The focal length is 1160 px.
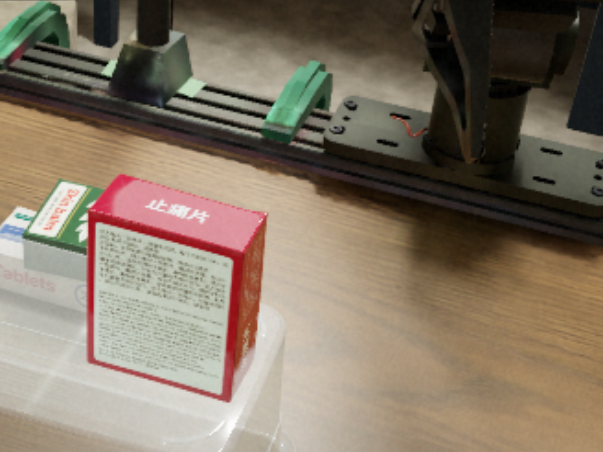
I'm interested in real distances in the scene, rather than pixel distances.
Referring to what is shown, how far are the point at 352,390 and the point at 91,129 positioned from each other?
0.318 m

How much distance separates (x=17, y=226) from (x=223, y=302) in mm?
280

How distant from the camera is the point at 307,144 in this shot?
85.3cm

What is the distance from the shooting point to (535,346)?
2.358 feet

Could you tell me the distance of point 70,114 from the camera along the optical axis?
0.881 metres

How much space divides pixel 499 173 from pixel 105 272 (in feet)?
1.281

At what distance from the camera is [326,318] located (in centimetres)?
72.0

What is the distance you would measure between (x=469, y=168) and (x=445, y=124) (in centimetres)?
3.4

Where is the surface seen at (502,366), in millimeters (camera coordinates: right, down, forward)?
(120, 84, 701)

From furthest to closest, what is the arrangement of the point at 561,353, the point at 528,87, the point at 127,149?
the point at 127,149 → the point at 528,87 → the point at 561,353

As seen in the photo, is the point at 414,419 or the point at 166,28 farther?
the point at 166,28

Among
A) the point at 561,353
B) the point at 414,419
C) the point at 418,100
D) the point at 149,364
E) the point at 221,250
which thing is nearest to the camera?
the point at 221,250

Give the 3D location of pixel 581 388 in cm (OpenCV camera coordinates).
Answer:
(16.5, 9.6, 69.2)

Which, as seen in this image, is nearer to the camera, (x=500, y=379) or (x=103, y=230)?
(x=103, y=230)

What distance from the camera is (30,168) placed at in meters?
0.819

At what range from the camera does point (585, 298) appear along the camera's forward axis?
0.762 meters

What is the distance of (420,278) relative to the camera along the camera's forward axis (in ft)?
2.500

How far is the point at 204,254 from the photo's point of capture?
0.468m

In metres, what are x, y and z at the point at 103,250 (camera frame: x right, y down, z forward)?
(-0.082, 0.010, 0.482)

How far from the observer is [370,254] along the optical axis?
0.777 metres

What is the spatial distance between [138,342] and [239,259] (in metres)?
0.073

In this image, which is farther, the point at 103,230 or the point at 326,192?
the point at 326,192

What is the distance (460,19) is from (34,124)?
473mm
